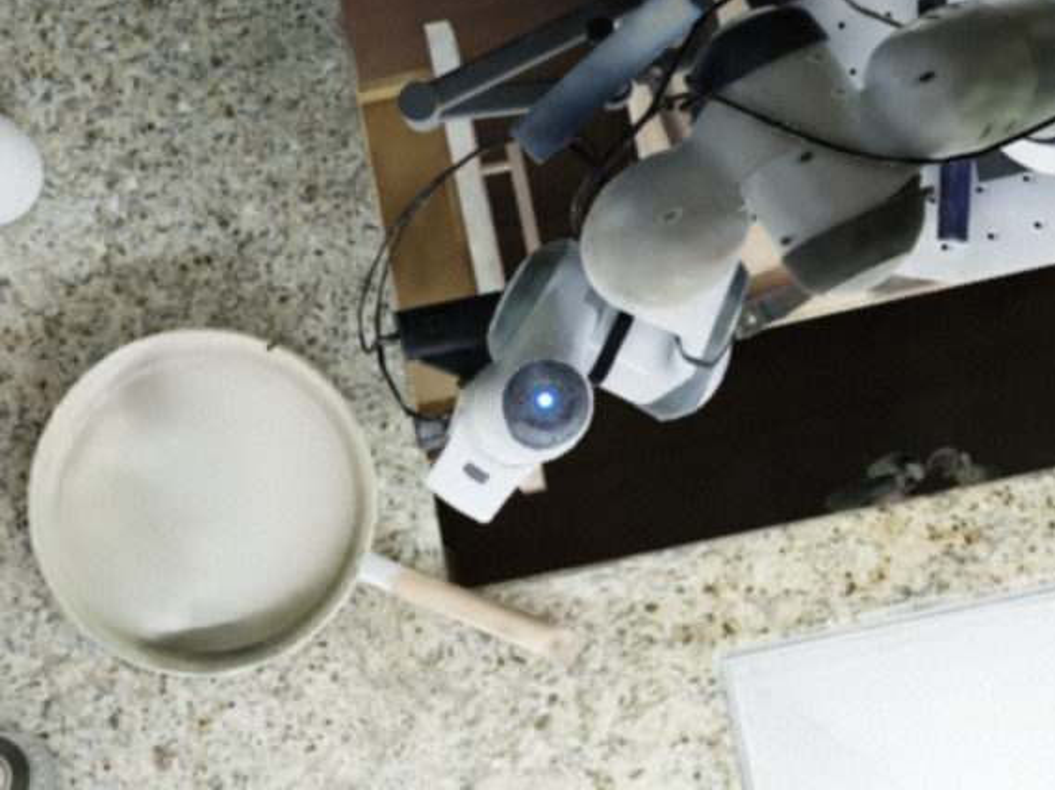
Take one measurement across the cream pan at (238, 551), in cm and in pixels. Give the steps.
True span ≈ 23.6 cm
Edges: (297, 354), (306, 641)
Span in pixels = √((306 − 297)² + (641 − 354)²) = 287 px
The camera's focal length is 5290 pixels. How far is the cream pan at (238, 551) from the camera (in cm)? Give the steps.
Distance = focal length × true span ÷ span in pixels = 5290 × 23.6 ÷ 287 = 435.0 cm
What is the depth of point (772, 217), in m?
3.83
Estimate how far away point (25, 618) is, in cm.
439.2
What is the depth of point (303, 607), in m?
4.38
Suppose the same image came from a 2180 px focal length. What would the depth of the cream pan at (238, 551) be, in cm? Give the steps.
Distance = focal length × true span ÷ span in pixels = 2180 × 23.6 ÷ 287 = 179.3 cm
